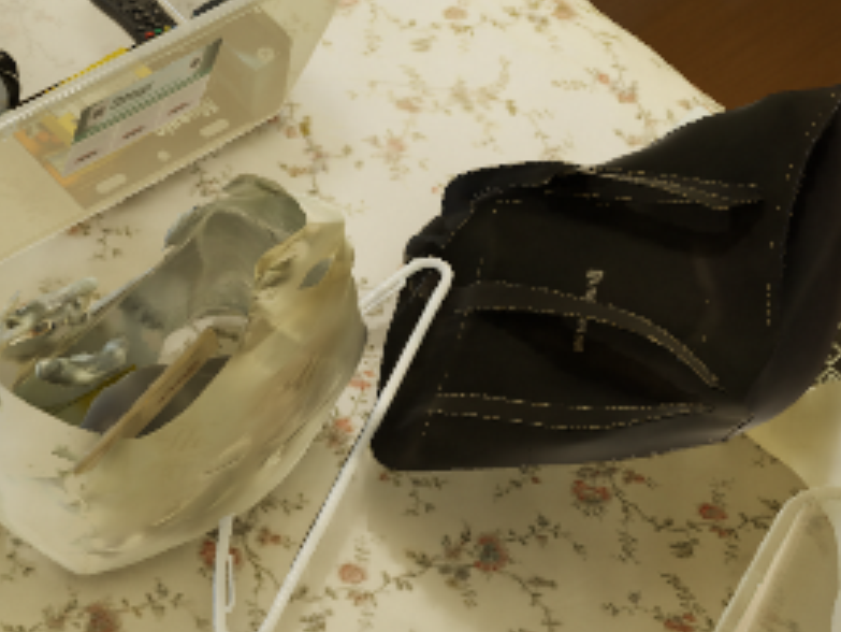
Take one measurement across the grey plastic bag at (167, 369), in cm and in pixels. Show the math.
Actual span ≈ 20.1 cm
Edges: (123, 283), (242, 512)
Apparent span = √((242 − 123)² + (512 − 283)²) = 258 px
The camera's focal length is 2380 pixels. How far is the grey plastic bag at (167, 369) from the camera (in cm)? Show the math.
Distance from the camera = focal length × actual span ÷ apparent span = 2380 × 20.1 ÷ 258 = 185.4 cm
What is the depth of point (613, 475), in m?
2.002
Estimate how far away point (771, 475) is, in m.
2.034
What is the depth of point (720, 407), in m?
1.858
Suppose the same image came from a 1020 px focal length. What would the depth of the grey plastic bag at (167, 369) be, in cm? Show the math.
Distance from the camera = focal length × actual span ÷ apparent span = 1020 × 20.1 ÷ 258 = 79.5 cm
